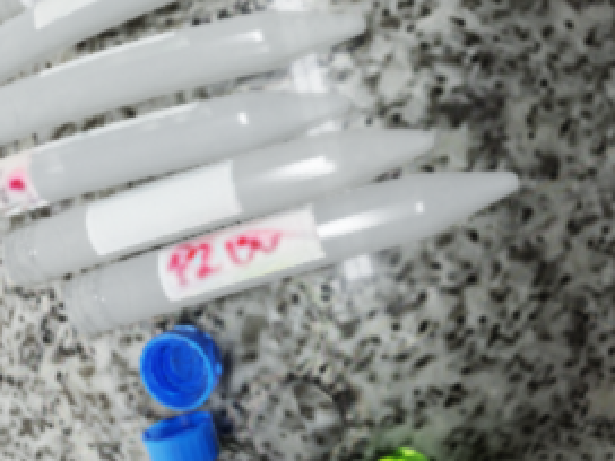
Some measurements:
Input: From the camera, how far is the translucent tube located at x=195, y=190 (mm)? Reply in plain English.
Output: The distance between the lens and the translucent tube located at x=195, y=190 is 125 mm.
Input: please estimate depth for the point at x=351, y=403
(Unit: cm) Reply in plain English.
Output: The point at x=351, y=403 is at a depth of 13.9 cm.
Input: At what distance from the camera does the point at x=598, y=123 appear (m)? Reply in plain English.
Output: From the lens, the point at x=598, y=123 is about 0.123 m away.
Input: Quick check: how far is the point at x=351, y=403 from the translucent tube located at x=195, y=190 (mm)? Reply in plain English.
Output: The distance separating the point at x=351, y=403 and the translucent tube located at x=195, y=190 is roughly 68 mm.
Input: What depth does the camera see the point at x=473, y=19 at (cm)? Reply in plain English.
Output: Looking through the camera, the point at x=473, y=19 is about 12.7 cm away.
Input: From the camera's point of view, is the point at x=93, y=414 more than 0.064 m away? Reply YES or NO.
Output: YES
